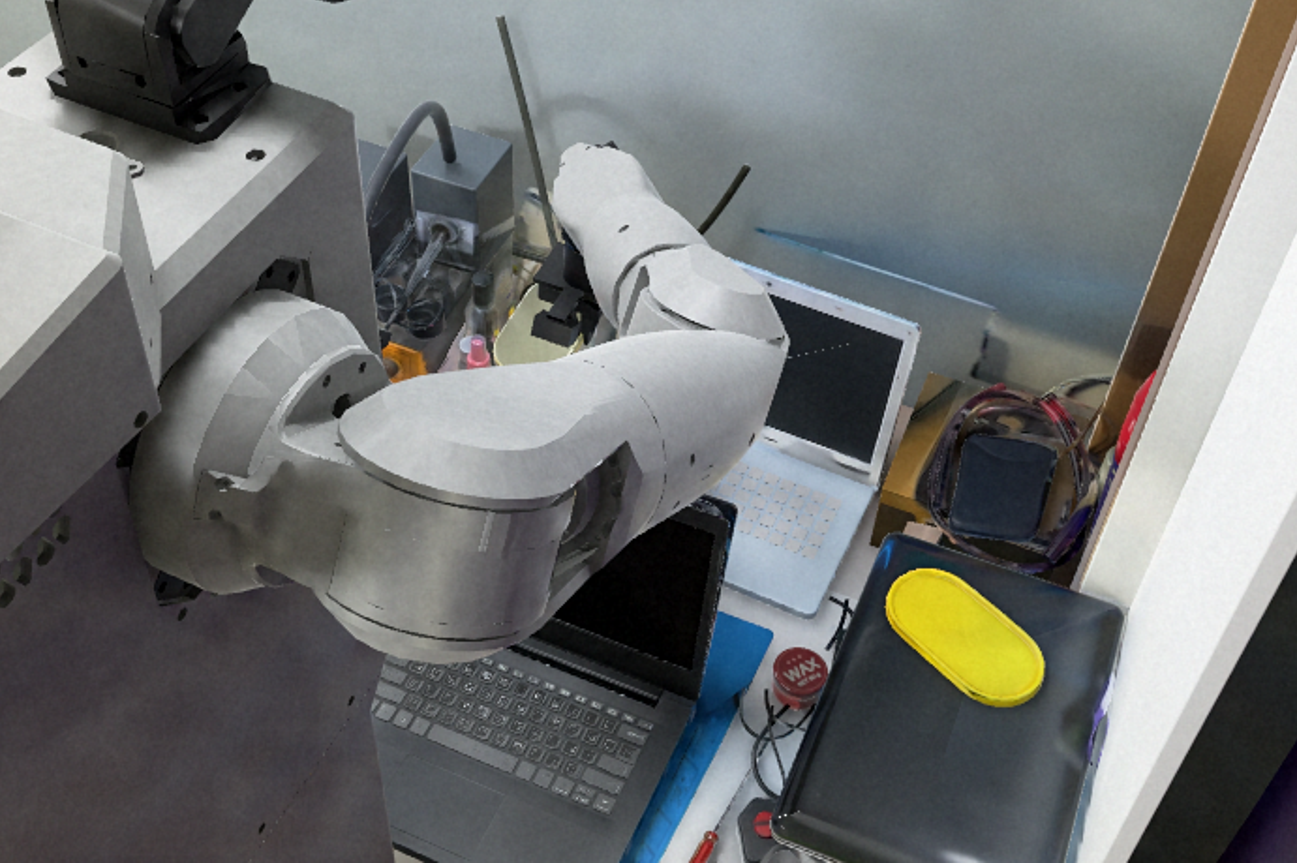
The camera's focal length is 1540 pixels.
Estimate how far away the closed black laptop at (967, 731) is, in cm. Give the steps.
True size ≈ 23.9 cm
Edges: (824, 683), (1086, 771)
Size in pixels = √((1086 - 824)² + (771 - 683)²) = 276 px
Depth = focal length × true size / size in pixels = 1540 × 23.9 / 276 = 133.4 cm
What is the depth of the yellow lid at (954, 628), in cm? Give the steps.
True size ≈ 16.6 cm
Edges: (898, 579), (1033, 696)
Size in pixels = √((1033 - 898)² + (696 - 579)²) = 179 px
Depth = focal length × true size / size in pixels = 1540 × 16.6 / 179 = 142.8 cm
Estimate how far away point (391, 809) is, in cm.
142.8
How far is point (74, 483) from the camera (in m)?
0.607
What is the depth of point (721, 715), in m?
1.535
